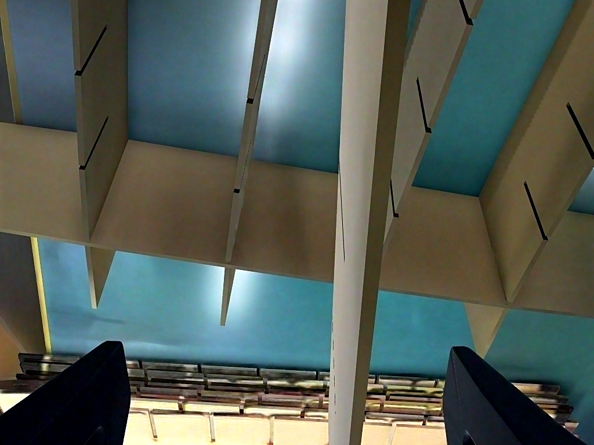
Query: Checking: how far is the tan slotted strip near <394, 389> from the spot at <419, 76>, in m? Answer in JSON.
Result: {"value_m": 0.353}
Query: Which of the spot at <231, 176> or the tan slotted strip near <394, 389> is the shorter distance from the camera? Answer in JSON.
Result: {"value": "spot at <231, 176>"}
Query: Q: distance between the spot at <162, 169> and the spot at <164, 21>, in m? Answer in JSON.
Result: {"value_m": 0.096}
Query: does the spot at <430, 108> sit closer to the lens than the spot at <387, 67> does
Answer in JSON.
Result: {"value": false}
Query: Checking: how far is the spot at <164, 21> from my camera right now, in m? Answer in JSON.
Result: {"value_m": 0.384}
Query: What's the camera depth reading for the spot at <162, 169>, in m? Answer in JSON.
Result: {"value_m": 0.428}
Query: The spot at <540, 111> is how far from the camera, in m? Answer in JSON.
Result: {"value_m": 0.386}
